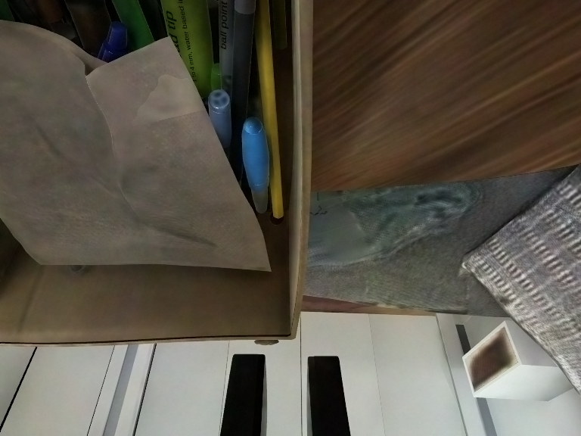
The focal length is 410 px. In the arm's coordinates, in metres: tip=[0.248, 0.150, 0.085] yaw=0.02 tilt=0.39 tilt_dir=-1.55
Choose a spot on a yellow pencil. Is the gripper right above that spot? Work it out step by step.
Yellow pencil: pixel (265, 76)
Going straight down, the gripper lands at: (288, 31)
Offset right in the picture ≈ -0.009 m
Offset up in the picture ≈ 0.006 m, ignoring height (the point only appears below the landing spot because of the viewpoint)
Picture right, in the arm's axes = (cos(yaw), sin(yaw)) = (cos(0.02), sin(0.02)) = (1.000, 0.020)
Picture up, in the arm's axes = (-sin(yaw), cos(yaw)) = (-0.020, 1.000)
Move = offset right * picture right + offset up * picture up = -0.009 * (1.000, 0.020) + 0.006 * (-0.020, 1.000) = (-0.009, 0.006) m
Goal = tip + move = (0.248, 0.150) + (-0.009, 0.006) = (0.239, 0.156) m
Length of the move = sqrt((-0.009)^2 + 0.006^2) = 0.011 m
Lined up (within 0.02 m)? 0.011 < 0.02, so yes
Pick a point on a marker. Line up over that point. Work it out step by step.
Marker: pixel (262, 197)
Going straight down, the gripper lands at: (288, 31)
Offset right in the picture ≈ -0.013 m
Offset up in the picture ≈ -0.066 m
Picture right, in the arm's axes = (cos(yaw), sin(yaw)) = (cos(0.02), sin(0.02)) = (1.000, 0.020)
Picture up, in the arm's axes = (-sin(yaw), cos(yaw)) = (-0.020, 1.000)
Move = offset right * picture right + offset up * picture up = -0.013 * (1.000, 0.020) + (-0.066) * (-0.020, 1.000) = (-0.012, -0.066) m
Goal = tip + move = (0.248, 0.150) + (-0.012, -0.066) = (0.236, 0.084) m
Length of the move = sqrt((-0.012)^2 + (-0.066)^2) = 0.067 m
Lined up before moving (within 0.02 m)? 0.067 >= 0.02, so no
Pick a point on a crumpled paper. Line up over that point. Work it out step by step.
Crumpled paper: pixel (115, 212)
Going straight down, the gripper lands at: (288, 31)
Offset right in the picture ≈ -0.085 m
Offset up in the picture ≈ -0.058 m
Picture right, in the arm's axes = (cos(yaw), sin(yaw)) = (cos(0.02), sin(0.02)) = (1.000, 0.020)
Picture up, in the arm's axes = (-sin(yaw), cos(yaw)) = (-0.020, 1.000)
Move = offset right * picture right + offset up * picture up = -0.085 * (1.000, 0.020) + (-0.058) * (-0.020, 1.000) = (-0.084, -0.060) m
Goal = tip + move = (0.248, 0.150) + (-0.084, -0.060) = (0.164, 0.090) m
Length of the move = sqrt((-0.084)^2 + (-0.060)^2) = 0.103 m
Lined up before moving (within 0.02 m)? 0.103 >= 0.02, so no
